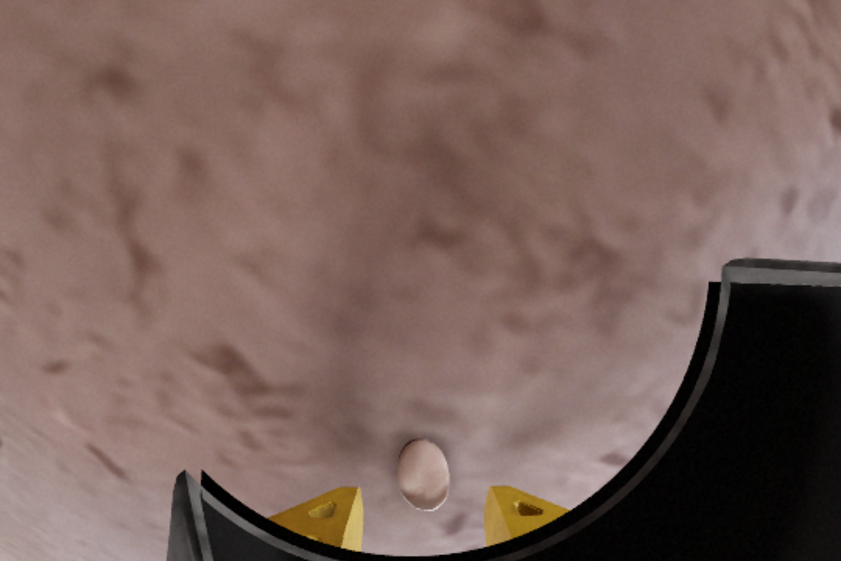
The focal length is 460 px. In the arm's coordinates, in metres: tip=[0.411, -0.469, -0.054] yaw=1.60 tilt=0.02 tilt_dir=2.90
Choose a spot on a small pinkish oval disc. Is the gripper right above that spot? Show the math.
Small pinkish oval disc: pixel (432, 480)
Spot straight below the gripper: (423, 480)
Gap right in the picture ≈ 0.002 m
Gap up in the picture ≈ 0.000 m
Picture right, in the arm's axes = (cos(yaw), sin(yaw)) = (cos(1.60), sin(1.60)) = (-0.029, 1.000)
Picture up, in the arm's axes = (-sin(yaw), cos(yaw)) = (-1.000, -0.029)
Move = gap right · picture right + gap up · picture up = 0.002 · (-0.029, 1.000) + 0.000 · (-1.000, -0.029) = (0.000, 0.002) m
New position = tip + move = (0.411, -0.469) + (0.000, 0.002) = (0.411, -0.467) m
Length of the move = √(0.000² + 0.002²) = 0.002 m
Lined up (within 0.02 m)? 0.002 < 0.02, so yes
